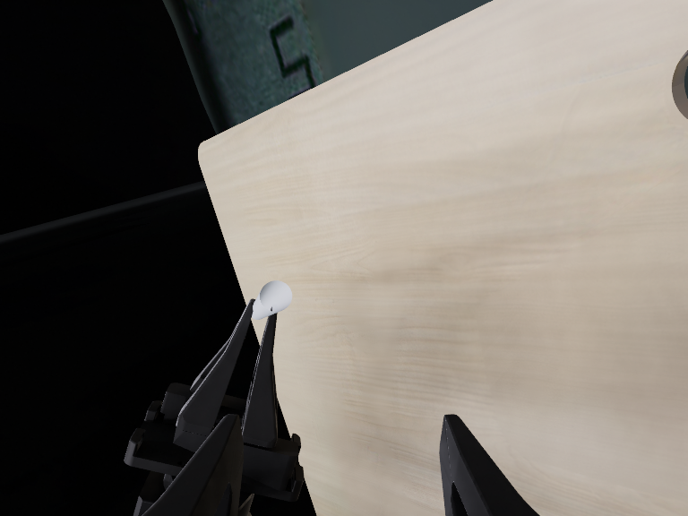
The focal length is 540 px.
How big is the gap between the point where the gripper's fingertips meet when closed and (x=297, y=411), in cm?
60.1

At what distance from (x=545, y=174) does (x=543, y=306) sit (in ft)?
0.320

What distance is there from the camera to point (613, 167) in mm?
326

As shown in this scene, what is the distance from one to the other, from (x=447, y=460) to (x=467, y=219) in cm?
30.9

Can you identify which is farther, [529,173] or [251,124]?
[251,124]

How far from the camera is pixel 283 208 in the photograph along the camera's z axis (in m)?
0.583

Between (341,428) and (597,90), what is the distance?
18.46 inches

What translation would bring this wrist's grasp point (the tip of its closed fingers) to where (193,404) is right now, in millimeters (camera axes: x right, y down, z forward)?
(-83, 40, 172)

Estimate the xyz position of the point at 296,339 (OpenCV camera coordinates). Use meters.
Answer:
(-0.058, 0.098, 0.653)

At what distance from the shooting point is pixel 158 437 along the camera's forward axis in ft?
1.080

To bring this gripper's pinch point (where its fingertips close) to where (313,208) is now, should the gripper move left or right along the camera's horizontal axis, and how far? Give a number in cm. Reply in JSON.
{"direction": "left", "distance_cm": 3.1}

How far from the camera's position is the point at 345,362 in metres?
0.595

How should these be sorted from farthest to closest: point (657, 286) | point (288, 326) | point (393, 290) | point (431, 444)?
point (288, 326), point (431, 444), point (393, 290), point (657, 286)

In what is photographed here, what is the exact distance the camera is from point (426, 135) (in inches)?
16.42

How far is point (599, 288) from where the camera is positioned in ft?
1.172

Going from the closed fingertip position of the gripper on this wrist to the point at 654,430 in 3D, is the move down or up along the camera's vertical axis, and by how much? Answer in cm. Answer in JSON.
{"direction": "down", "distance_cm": 7.3}

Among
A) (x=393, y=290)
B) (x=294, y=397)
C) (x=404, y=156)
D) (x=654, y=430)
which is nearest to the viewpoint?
(x=654, y=430)

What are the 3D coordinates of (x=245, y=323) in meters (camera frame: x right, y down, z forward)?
(-0.058, 0.039, 0.321)

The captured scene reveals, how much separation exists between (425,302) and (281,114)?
23.1 centimetres

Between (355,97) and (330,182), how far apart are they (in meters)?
0.089

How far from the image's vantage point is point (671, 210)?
0.311 metres

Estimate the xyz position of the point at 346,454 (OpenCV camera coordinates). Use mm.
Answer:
(3, 238, 657)

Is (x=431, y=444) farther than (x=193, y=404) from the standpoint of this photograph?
Yes

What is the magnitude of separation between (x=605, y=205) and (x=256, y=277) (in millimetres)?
434

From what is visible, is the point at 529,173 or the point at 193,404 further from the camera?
the point at 529,173

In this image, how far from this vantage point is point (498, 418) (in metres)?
0.460

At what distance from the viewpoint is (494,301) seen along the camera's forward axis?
1.385 ft
